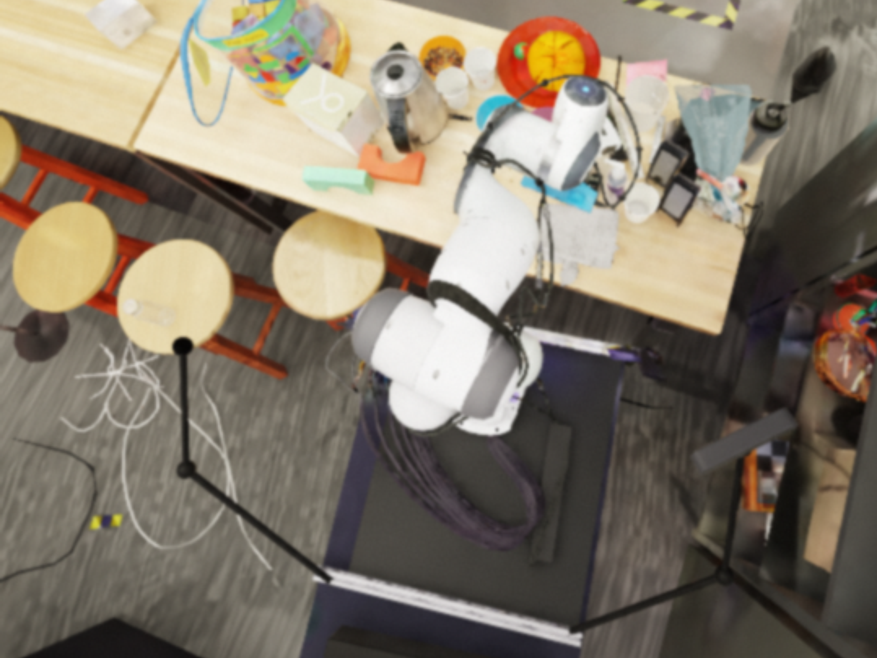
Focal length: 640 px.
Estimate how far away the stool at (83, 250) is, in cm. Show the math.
Real size ≈ 32.4 cm
Endpoints: (50, 312), (105, 212)
Size in the image = √((105 - 50)² + (312 - 212)²) = 114 px
Distance from the camera = focal length × real size / size in the image = 640 × 32.4 / 114 = 181.9 cm
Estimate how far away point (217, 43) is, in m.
1.410
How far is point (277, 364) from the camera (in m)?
2.372
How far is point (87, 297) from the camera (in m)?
1.890
